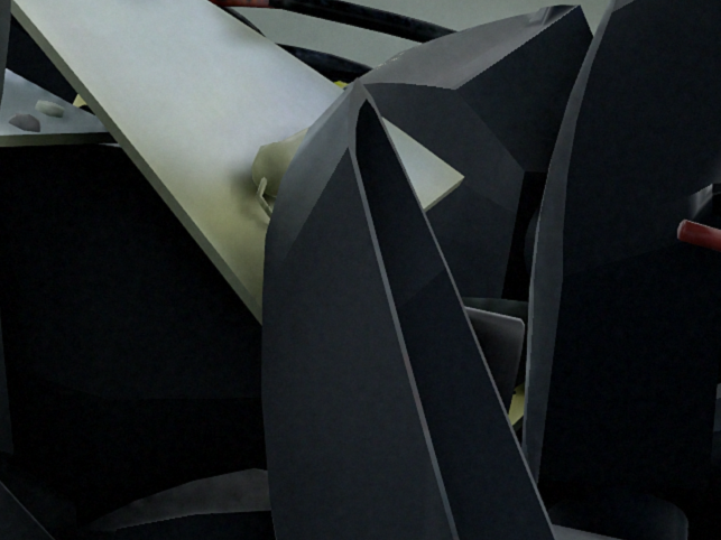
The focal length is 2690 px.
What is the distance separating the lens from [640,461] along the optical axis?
27.8 cm

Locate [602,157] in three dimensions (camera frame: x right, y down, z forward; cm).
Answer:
(2.6, -1.2, 29.3)

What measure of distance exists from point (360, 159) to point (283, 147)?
0.011m

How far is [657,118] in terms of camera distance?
0.962 feet

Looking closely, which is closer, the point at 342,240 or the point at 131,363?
the point at 342,240

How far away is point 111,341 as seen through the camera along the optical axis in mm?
244

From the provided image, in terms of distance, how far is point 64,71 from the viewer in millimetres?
245

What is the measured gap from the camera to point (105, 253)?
24.7cm

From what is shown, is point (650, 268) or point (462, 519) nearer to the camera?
point (462, 519)

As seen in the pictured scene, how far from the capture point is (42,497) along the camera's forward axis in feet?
0.809

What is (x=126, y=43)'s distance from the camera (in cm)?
25.2

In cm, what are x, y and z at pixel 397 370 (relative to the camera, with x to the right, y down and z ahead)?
(0.3, 0.8, 20.2)

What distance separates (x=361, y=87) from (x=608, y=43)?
79 mm

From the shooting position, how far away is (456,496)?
0.234 meters

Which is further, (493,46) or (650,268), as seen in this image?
(493,46)

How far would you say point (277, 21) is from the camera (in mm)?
576

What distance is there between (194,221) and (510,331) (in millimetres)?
34

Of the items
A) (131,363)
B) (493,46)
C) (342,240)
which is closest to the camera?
(342,240)

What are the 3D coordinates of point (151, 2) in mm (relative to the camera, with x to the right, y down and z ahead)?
(-20, -26, 262)

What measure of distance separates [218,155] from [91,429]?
1.08 inches

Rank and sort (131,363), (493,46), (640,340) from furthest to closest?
(493,46)
(640,340)
(131,363)
